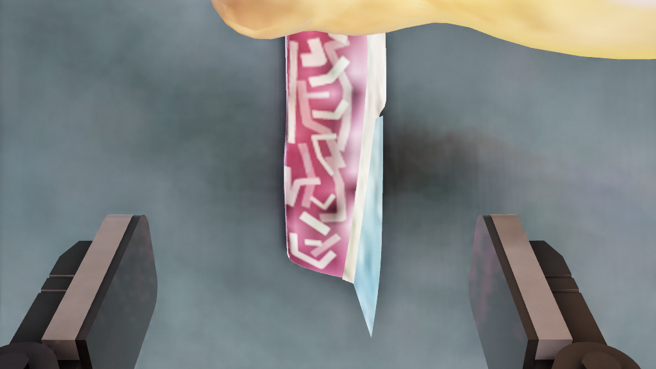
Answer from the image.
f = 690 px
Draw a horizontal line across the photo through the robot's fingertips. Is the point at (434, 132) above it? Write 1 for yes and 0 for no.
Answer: 1.
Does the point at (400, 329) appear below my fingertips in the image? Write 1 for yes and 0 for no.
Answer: 1.
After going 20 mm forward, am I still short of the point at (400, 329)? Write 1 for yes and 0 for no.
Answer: 1
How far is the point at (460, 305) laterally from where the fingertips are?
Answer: Something like 40 mm right.
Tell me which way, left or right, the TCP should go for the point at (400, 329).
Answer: My answer: right.
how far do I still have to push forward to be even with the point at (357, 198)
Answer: Close to 32 mm.
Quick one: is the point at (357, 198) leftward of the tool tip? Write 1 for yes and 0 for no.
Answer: 0
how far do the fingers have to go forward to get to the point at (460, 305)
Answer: 37 mm more.
